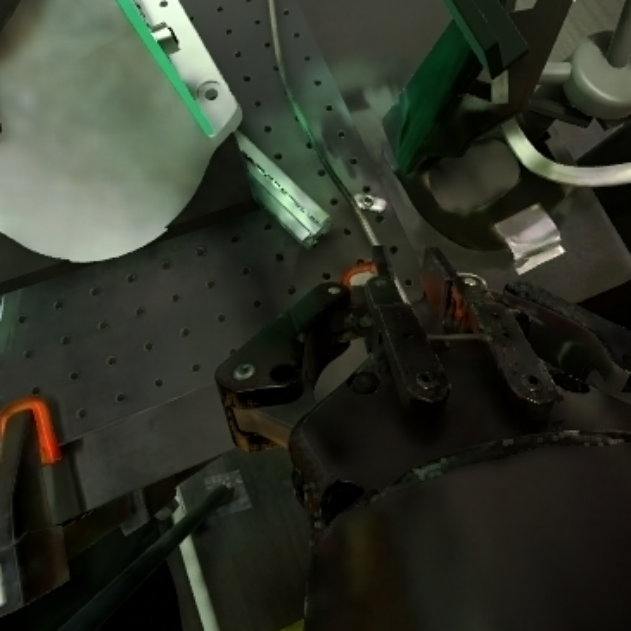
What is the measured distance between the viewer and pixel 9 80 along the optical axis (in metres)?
0.120

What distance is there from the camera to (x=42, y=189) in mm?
159

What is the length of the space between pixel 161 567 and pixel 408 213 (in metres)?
1.035

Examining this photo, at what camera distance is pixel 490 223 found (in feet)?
0.697

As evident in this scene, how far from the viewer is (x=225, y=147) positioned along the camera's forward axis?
0.208 meters

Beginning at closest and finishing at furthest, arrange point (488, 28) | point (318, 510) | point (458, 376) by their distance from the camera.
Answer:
point (318, 510)
point (458, 376)
point (488, 28)

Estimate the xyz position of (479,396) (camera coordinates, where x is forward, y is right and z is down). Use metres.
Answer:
(0.079, 0.044, 0.020)

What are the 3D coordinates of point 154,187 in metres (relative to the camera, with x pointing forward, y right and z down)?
(0.188, -0.083, -0.074)

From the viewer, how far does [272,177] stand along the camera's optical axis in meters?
0.209

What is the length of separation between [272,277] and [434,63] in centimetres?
16.9

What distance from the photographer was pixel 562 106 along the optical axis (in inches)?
5.72

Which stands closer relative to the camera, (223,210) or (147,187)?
(147,187)

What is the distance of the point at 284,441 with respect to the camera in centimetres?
9.1

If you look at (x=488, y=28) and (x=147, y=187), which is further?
(x=147, y=187)

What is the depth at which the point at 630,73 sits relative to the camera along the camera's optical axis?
0.404 ft

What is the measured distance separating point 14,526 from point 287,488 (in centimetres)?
94.1

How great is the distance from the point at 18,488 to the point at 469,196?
33.1cm

